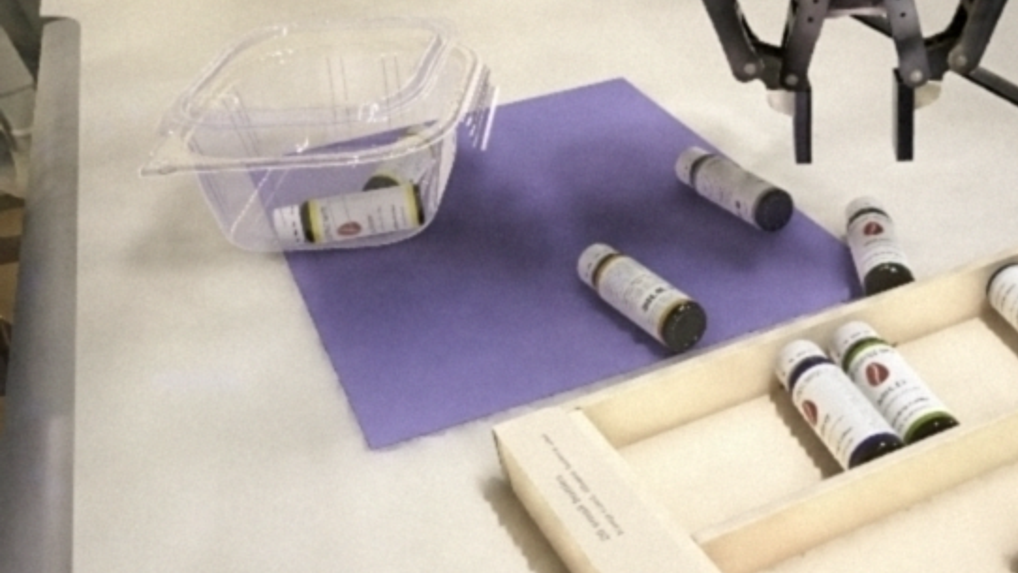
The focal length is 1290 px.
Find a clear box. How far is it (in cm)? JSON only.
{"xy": [331, 134], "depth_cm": 82.0}
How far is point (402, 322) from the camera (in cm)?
62.1
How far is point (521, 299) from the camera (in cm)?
63.1
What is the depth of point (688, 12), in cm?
101.3
